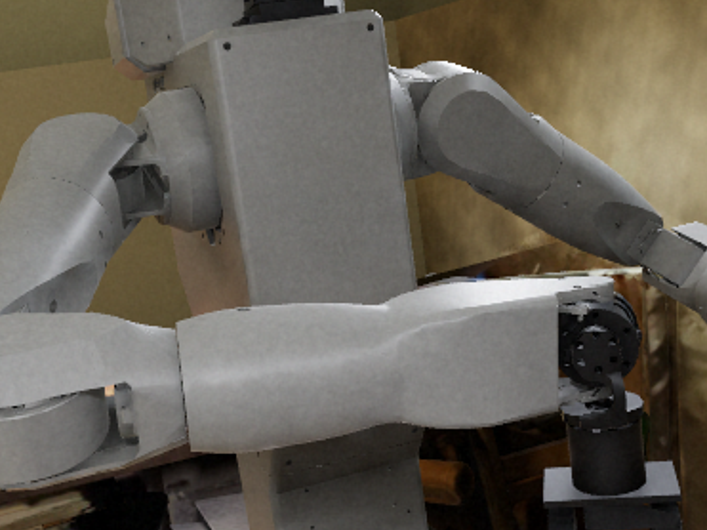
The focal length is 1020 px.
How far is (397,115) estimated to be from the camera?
1137 mm

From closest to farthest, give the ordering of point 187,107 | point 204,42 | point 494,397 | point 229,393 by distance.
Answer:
point 229,393 → point 494,397 → point 204,42 → point 187,107

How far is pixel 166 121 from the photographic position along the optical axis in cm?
106.9

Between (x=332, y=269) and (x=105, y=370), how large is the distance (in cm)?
41.1

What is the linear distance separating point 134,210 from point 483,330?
491 millimetres

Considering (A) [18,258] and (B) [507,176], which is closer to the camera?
(A) [18,258]

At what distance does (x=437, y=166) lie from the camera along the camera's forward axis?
1210mm

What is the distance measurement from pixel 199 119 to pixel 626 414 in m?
0.541

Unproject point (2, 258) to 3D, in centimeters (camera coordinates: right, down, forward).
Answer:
(-28.1, -0.6, 81.3)

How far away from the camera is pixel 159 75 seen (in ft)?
4.090

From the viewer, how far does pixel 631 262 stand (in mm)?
1403

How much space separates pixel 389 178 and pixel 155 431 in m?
0.458

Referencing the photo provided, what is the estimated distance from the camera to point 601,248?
1.353 metres

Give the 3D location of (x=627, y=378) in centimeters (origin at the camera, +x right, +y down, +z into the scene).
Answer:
(56.9, 23.6, 214.2)

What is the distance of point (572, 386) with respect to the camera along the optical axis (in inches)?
31.40

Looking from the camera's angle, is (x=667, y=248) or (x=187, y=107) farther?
(x=667, y=248)

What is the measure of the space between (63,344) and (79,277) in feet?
0.672

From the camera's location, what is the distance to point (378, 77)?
1.059 meters

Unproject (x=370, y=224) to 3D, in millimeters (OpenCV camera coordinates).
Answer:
(18, -42, 1072)

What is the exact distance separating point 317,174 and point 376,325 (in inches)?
13.58

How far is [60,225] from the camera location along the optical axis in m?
0.878

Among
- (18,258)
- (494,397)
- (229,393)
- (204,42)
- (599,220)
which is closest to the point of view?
(229,393)

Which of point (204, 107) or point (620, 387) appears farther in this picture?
point (204, 107)
